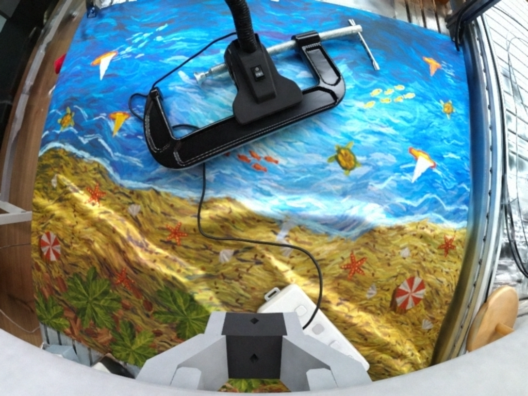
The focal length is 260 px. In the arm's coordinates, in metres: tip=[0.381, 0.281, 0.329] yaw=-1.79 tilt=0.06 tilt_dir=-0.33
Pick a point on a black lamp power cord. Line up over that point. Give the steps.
Black lamp power cord: pixel (229, 238)
Going straight down, the gripper lands at: (254, 230)
Gap right in the picture ~ -0.034 m
Gap up in the picture ~ -0.011 m
Picture right, in the arm's axes = (cos(yaw), sin(yaw)) = (cos(-1.79), sin(-1.79)) = (-0.217, -0.976)
Picture up, in the arm's axes = (-sin(yaw), cos(yaw)) = (0.976, -0.217)
Move = gap right * picture right + gap up * picture up = -0.034 * (-0.217, -0.976) + (-0.011) * (0.976, -0.217) = (-0.003, 0.036) m
Goal = tip + move = (0.381, 0.281) + (-0.003, 0.036) = (0.378, 0.317) m
Distance to move = sqrt((-0.003)**2 + 0.036**2) = 0.036 m
Lined up before moving (within 0.02 m)? 0.036 >= 0.02, so no
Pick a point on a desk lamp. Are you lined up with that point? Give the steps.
Desk lamp: pixel (262, 89)
Going straight down, the gripper lands at: (254, 230)
Gap right in the picture ~ 0.006 m
Gap up in the picture ~ 0.183 m
Picture right, in the arm's axes = (cos(yaw), sin(yaw)) = (cos(-1.79), sin(-1.79)) = (-0.217, -0.976)
Picture up, in the arm's axes = (-sin(yaw), cos(yaw)) = (0.976, -0.217)
Move = gap right * picture right + gap up * picture up = 0.006 * (-0.217, -0.976) + 0.183 * (0.976, -0.217) = (0.177, -0.046) m
Goal = tip + move = (0.381, 0.281) + (0.177, -0.046) = (0.558, 0.235) m
Distance to move = sqrt(0.177**2 + (-0.046)**2) = 0.183 m
Lined up (within 0.02 m)? 0.183 >= 0.02, so no
